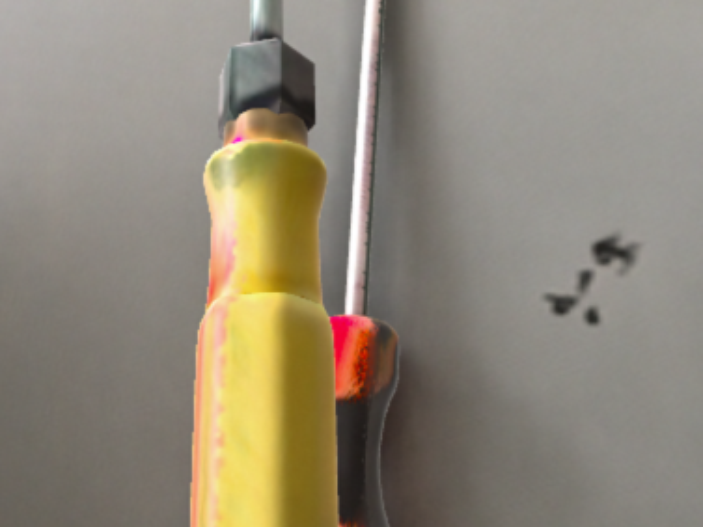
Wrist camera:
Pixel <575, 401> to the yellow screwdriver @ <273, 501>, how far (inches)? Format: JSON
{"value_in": 4.6}
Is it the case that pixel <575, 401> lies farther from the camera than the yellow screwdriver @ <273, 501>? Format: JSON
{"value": true}
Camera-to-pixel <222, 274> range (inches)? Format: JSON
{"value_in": 4.1}
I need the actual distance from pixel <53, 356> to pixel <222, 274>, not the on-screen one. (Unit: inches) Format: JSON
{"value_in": 4.6}
